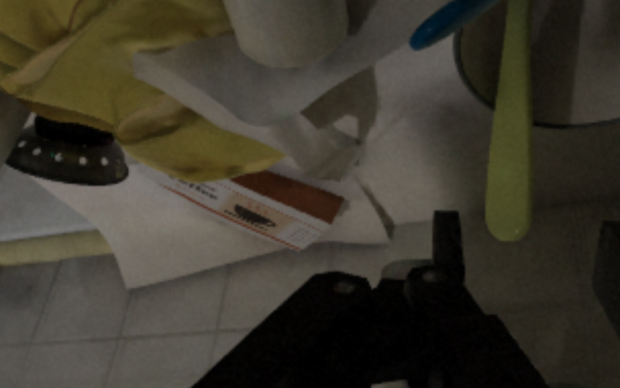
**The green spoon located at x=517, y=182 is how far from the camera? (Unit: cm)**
21.8cm

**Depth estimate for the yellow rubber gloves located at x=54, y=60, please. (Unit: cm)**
33.1cm

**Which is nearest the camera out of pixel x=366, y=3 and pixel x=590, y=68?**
Pixel x=590, y=68

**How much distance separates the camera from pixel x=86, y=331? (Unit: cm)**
62.5cm

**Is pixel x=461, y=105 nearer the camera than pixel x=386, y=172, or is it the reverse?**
Pixel x=461, y=105

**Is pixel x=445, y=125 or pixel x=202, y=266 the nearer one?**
Pixel x=445, y=125

